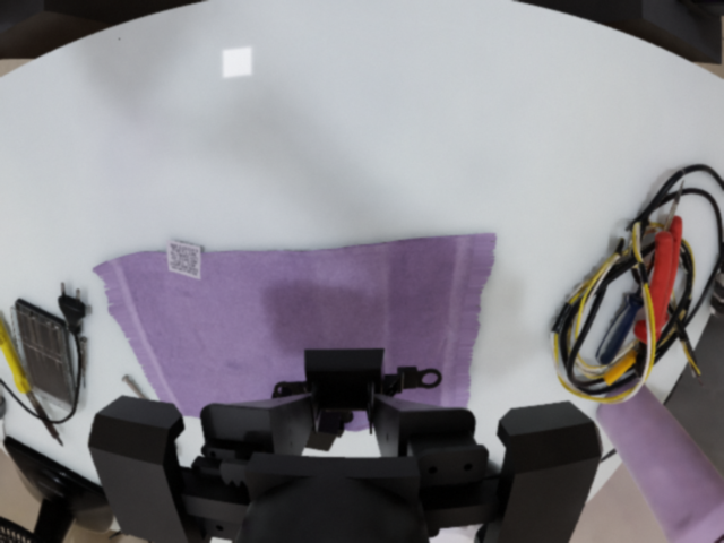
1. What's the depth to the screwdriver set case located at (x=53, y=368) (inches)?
10.7in.
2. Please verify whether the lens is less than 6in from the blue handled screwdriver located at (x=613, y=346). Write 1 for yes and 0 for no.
0
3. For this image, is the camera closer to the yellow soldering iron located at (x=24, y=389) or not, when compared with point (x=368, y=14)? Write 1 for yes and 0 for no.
0
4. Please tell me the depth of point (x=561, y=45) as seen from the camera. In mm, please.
195mm.
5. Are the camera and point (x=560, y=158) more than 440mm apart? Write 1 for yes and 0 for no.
0
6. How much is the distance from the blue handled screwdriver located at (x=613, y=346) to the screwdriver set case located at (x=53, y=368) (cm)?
59.0cm.
